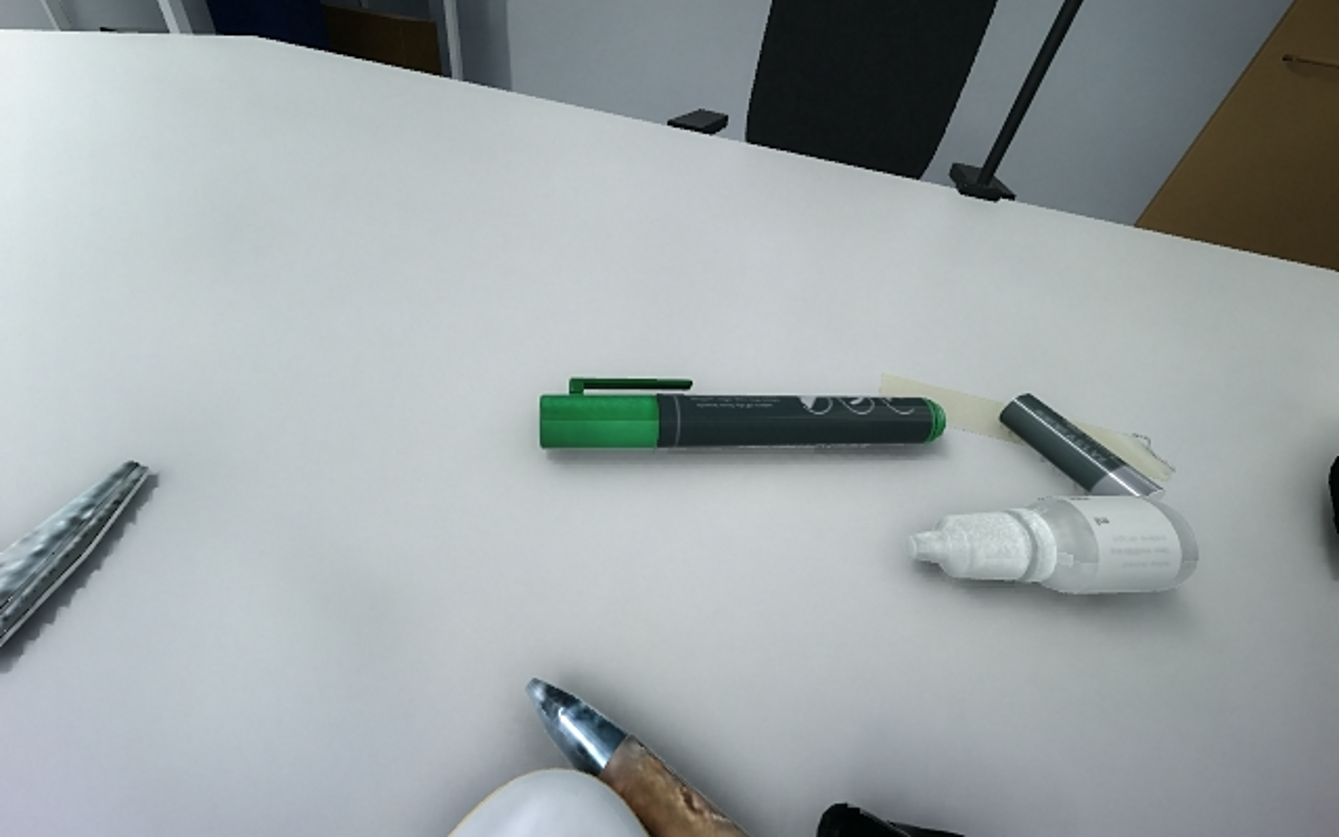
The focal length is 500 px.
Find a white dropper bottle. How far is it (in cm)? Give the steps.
Position in the image: (1143, 534)
Edge pixels: (1057, 545), (1196, 545)
Apparent size = 1196 - 1057 = 139 px
Actual size: about 3.0 cm
Depth = focal length * actual size / apparent size = 500 * 3.0 / 139 = 10.8 cm
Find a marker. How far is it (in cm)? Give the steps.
Position in the image: (683, 421)
Edge pixels: (800, 396), (800, 447)
Apparent size = 447 - 396 = 51 px
Actual size: about 1.5 cm
Depth = focal length * actual size / apparent size = 500 * 1.5 / 51 = 14.7 cm
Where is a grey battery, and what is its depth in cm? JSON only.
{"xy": [1114, 478], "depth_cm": 15.1}
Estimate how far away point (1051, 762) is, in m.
0.095
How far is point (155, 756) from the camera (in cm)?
7.7
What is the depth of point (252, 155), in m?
0.299
